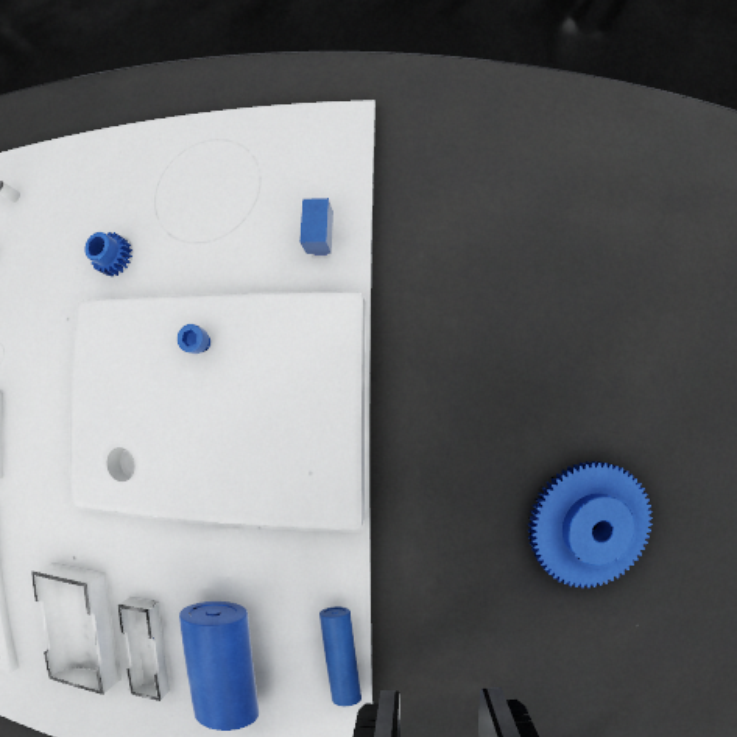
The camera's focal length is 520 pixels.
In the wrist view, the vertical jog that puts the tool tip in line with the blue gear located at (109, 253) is 18 centimeters up.
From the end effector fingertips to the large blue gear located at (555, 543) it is 11 centimeters.
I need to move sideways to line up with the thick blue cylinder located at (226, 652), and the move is 9 centimeters left.
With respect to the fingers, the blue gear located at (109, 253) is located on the left.
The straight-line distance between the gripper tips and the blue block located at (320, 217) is 21 centimeters.
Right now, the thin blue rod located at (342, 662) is 8 centimeters from the gripper tips.
